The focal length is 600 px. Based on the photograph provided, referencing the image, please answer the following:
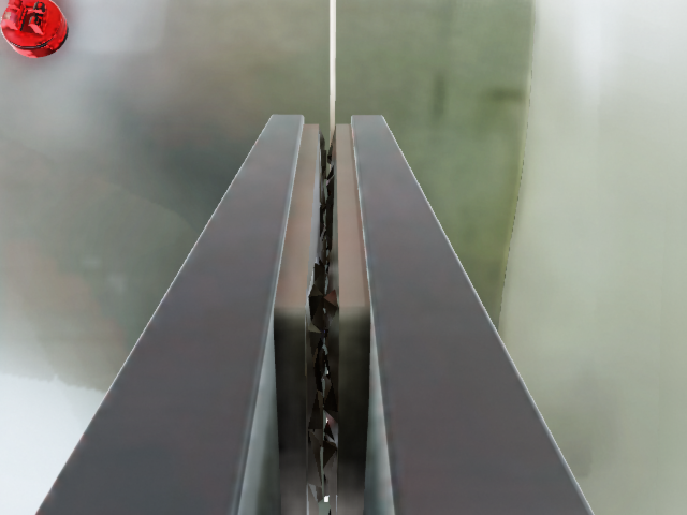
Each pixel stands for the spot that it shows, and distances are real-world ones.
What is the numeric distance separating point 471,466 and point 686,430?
121mm

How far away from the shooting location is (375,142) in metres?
0.066

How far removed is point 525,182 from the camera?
0.439 feet

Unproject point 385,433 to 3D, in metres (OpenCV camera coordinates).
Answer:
(0.002, 0.008, 0.027)

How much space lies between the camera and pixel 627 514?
0.119 meters

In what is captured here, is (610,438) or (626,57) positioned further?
(626,57)

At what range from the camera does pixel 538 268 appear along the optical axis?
0.425 feet

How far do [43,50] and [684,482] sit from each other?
0.161 meters

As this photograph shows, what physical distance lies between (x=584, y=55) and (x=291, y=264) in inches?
4.96

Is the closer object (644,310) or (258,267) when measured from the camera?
(258,267)

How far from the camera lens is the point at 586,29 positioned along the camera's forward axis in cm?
14.4

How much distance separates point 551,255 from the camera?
13.0 cm

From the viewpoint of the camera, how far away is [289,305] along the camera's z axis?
0.038m

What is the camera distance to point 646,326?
12.8cm

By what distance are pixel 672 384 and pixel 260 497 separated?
0.120 metres

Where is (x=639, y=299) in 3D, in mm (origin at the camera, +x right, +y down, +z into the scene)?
(63, 9, 129)

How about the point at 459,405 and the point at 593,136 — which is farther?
the point at 593,136
